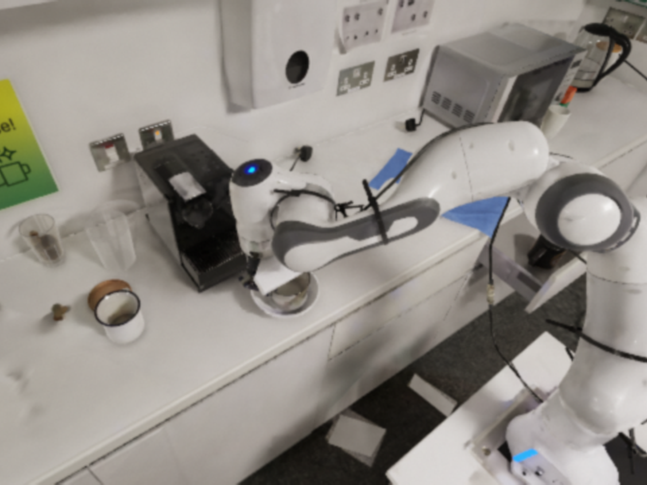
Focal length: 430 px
Judge whether the white mug located at x=119, y=310 lies more than 200 centimetres away from the camera.
No
Judge whether the grey microwave located at x=531, y=77 lies more than 100 centimetres away from the camera.
Yes
Judge whether the kettle located at x=593, y=70 lies more than 100 centimetres away from the camera.
Yes
Judge whether the black coffee machine located at x=183, y=167 lies more than 200 centimetres away from the camera.
No
Judge whether the clear plastic container located at x=115, y=243 lies more than 58 centimetres away from the camera.
Yes
Judge whether pixel x=42, y=482 lies more than 100 centimetres away from the camera.
No
